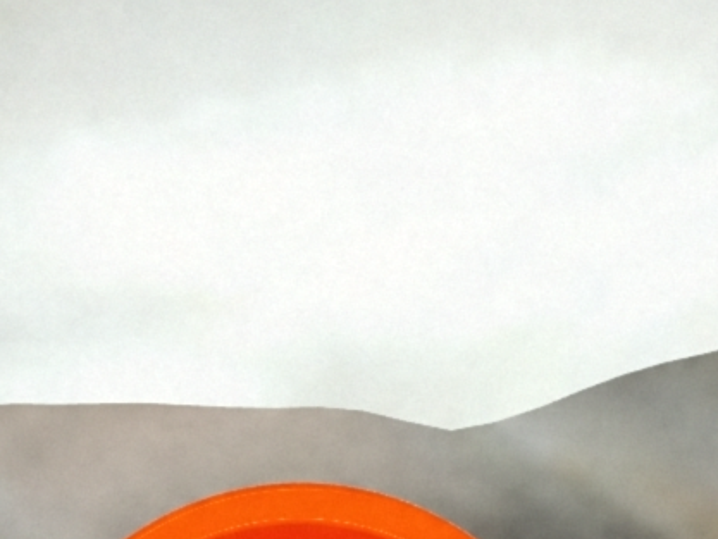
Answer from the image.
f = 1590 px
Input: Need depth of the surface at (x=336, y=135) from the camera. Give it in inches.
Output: 4.6 inches.
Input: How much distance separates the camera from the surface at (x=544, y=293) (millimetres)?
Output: 119 millimetres.
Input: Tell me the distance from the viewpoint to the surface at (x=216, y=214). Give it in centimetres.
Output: 11.6 centimetres.
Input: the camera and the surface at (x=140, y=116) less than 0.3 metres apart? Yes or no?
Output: Yes.
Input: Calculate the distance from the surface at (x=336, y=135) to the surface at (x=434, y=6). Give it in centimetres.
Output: 1.2 centimetres.
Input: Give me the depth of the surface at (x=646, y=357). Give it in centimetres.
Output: 12.0 centimetres.
